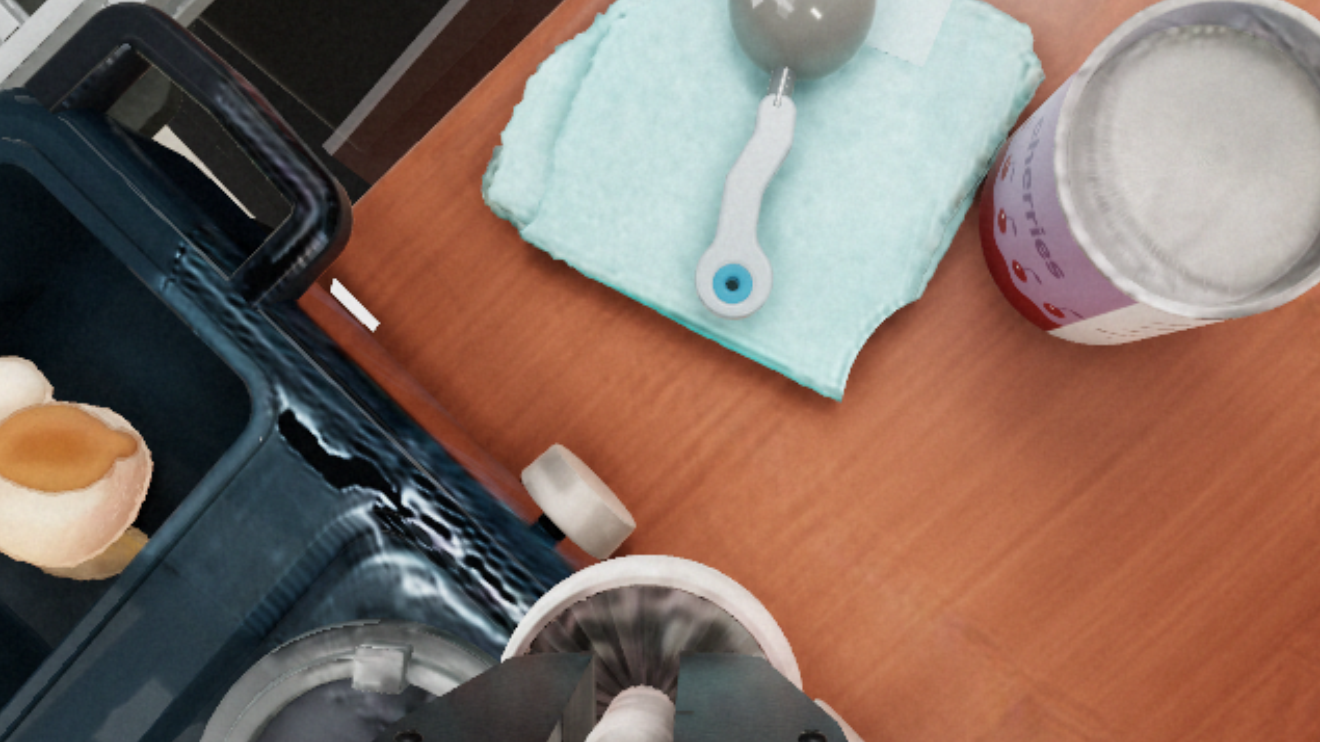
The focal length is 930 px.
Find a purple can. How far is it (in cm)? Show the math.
Location: (1030, 273)
Opposite edges: (1012, 135), (1130, 340)
Apparent size = √((1130 - 1012)² + (340 - 135)²) = 237 px
Actual size ≈ 5.6 cm
Distance = focal length × actual size / apparent size = 930 × 5.6 / 237 = 22.0 cm
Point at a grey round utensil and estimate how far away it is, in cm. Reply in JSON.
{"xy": [822, 17], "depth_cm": 21.2}
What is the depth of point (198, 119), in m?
0.739
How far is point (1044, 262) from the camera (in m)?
0.208
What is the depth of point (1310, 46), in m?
0.188
